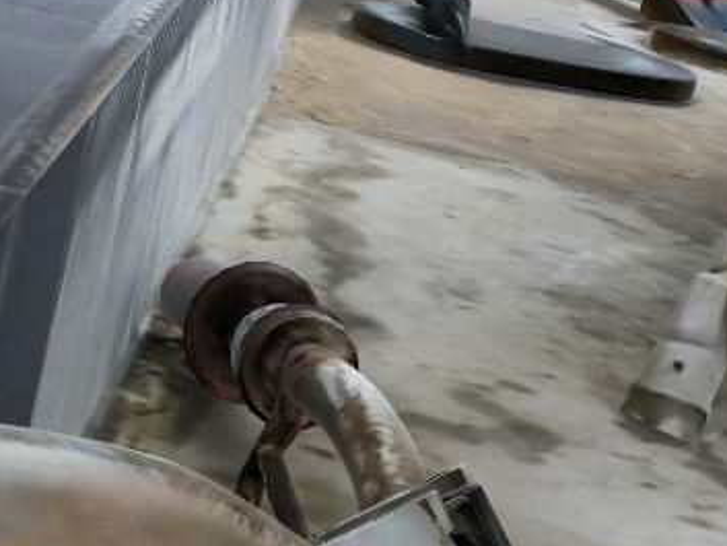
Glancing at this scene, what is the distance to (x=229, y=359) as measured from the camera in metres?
0.89

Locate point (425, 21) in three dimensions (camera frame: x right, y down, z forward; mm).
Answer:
(46, -185, 1720)

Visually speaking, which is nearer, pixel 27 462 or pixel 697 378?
pixel 27 462

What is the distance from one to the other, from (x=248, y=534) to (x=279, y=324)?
371 mm

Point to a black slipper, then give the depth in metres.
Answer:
(509, 56), 1.686 metres

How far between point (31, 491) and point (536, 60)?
1.33 meters

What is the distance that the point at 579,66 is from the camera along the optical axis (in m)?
1.70

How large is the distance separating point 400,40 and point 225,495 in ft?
4.11

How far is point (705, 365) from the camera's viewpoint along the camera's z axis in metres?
1.02

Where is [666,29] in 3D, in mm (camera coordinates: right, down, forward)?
(252, -202, 1942)

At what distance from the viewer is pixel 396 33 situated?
1681mm

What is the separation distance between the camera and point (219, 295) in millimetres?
891

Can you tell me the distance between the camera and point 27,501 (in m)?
0.39

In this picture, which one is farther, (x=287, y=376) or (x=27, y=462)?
(x=287, y=376)

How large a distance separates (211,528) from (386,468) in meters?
0.26

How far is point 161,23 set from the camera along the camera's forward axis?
31.62 inches

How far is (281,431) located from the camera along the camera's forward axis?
2.668 feet
